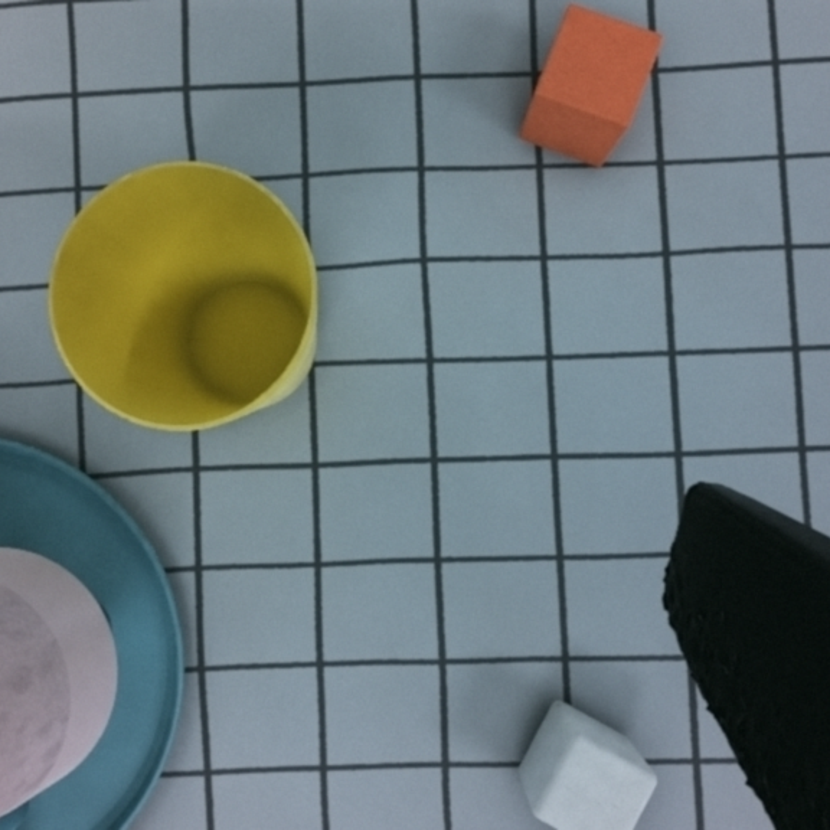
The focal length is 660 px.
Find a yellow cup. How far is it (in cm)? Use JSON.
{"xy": [131, 291], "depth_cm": 22.6}
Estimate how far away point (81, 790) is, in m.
0.26
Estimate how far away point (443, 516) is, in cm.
26.1
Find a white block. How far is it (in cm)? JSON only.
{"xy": [600, 767], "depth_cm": 22.3}
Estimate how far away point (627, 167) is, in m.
0.27
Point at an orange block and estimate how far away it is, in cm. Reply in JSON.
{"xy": [613, 65], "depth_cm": 23.2}
